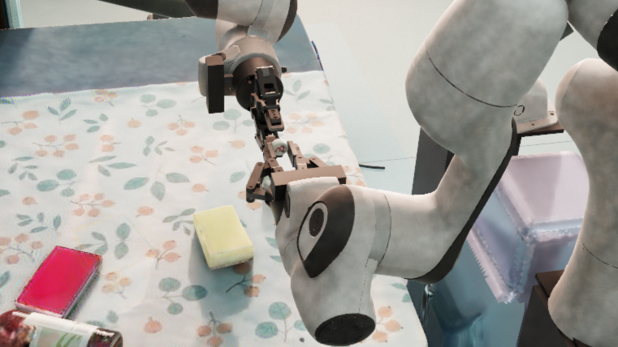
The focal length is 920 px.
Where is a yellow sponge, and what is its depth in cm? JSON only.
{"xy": [228, 242], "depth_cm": 135.8}
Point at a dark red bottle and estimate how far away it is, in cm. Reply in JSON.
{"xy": [8, 329], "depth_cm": 117.1}
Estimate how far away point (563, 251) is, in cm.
144.5
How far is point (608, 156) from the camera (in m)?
1.119
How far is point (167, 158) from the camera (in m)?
1.566
